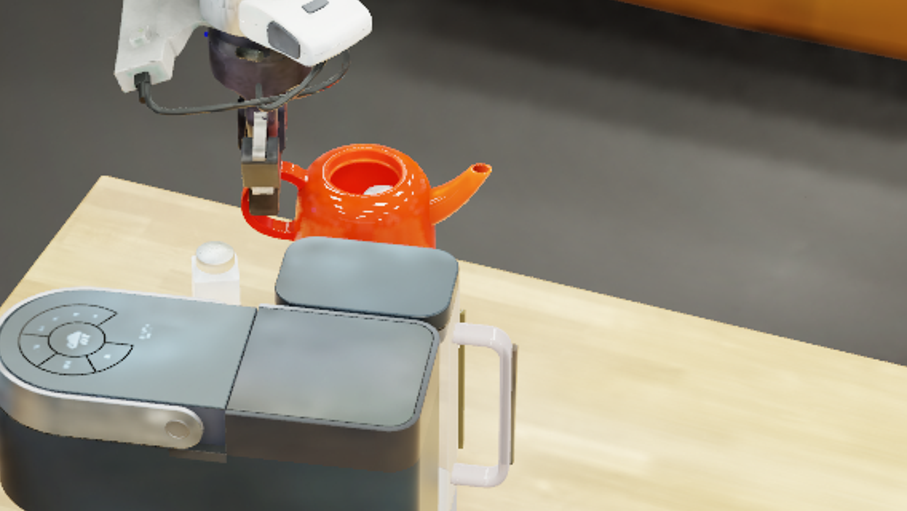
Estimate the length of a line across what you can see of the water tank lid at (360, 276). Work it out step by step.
Actual size ≈ 12.2 cm
Opposite edges: (281, 264), (456, 292)
Size in pixels = sqrt((456 - 281)^2 + (292 - 264)^2) = 177 px
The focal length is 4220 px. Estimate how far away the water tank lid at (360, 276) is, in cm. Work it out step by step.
Distance = focal length * actual size / size in pixels = 4220 * 12.2 / 177 = 290.9 cm
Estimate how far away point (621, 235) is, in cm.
465.7
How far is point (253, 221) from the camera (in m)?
3.199
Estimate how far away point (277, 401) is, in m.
2.756
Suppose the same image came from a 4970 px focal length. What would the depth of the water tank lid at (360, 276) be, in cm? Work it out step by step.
Distance = focal length * actual size / size in pixels = 4970 * 12.2 / 177 = 342.6 cm
